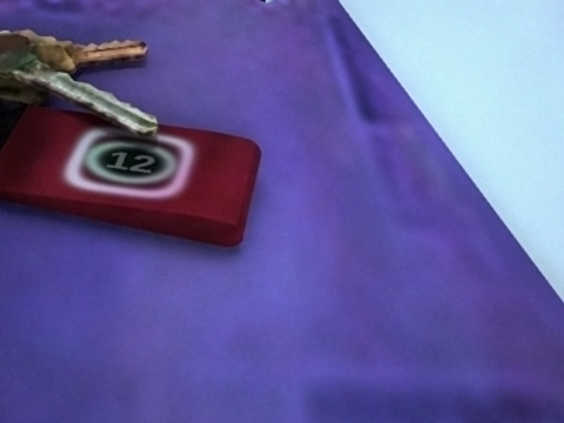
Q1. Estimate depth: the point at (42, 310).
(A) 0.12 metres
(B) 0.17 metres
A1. (A)

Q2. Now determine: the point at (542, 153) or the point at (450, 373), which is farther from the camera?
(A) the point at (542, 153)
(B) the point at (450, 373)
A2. (A)

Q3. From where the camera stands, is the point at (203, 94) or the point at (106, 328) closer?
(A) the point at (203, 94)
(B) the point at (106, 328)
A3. (B)

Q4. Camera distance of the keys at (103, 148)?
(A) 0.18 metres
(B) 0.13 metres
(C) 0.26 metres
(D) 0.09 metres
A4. (B)

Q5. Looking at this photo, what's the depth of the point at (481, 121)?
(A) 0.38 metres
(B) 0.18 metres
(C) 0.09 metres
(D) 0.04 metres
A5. (B)

